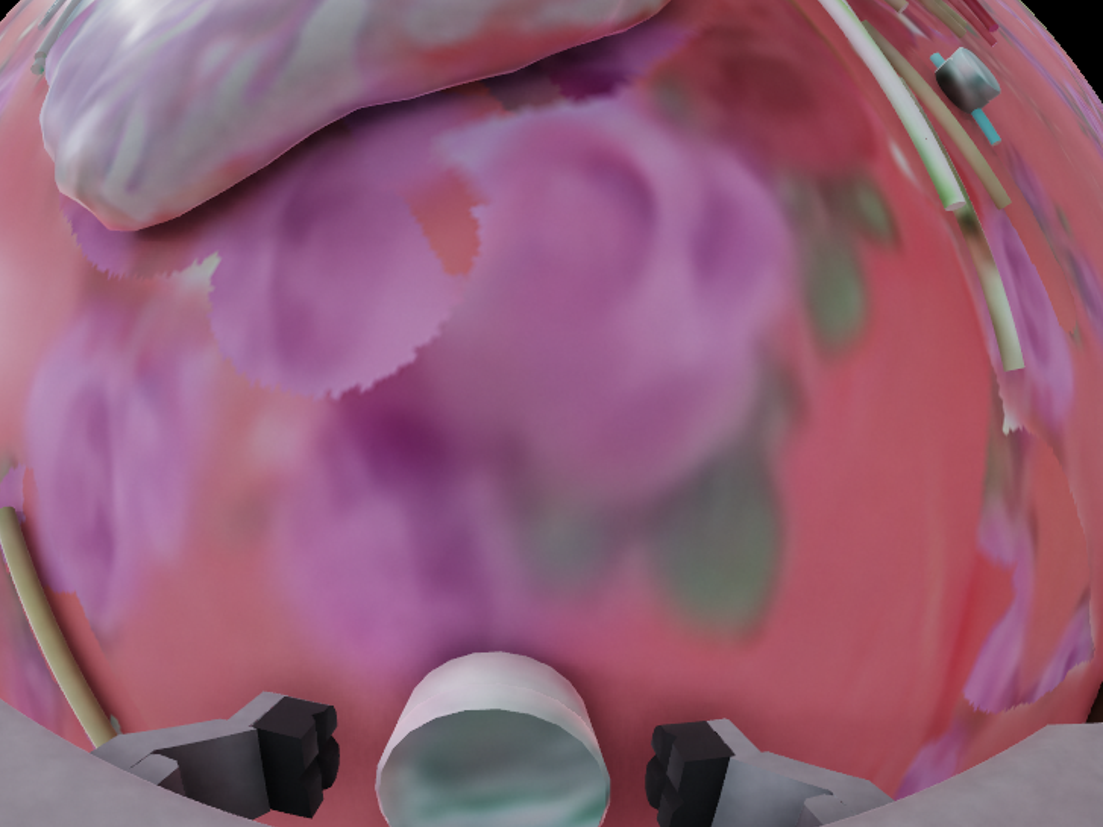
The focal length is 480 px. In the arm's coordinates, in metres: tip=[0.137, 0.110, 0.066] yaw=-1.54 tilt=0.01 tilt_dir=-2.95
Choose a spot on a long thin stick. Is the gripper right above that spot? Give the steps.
Long thin stick: at (23, 562)
Where the gripper would land: (494, 725)
Error right in the picture ~ -0.145 m
Error up in the picture ~ 0.019 m
Picture right, in the arm's axes = (cos(yaw), sin(yaw)) = (cos(-1.54), sin(-1.54)) = (0.031, -1.000)
Picture up, in the arm's axes = (-sin(yaw), cos(yaw)) = (1.000, 0.031)
Move = error right * picture right + error up * picture up = -0.145 * (0.031, -1.000) + 0.019 * (1.000, 0.031) = (0.015, 0.146) m
New position = tip + move = (0.137, 0.110) + (0.015, 0.146) = (0.152, 0.256) m
Length of the move = sqrt(0.015**2 + 0.146**2) = 0.147 m
Lined up (within 0.02 m)? 0.147 >= 0.02, so no
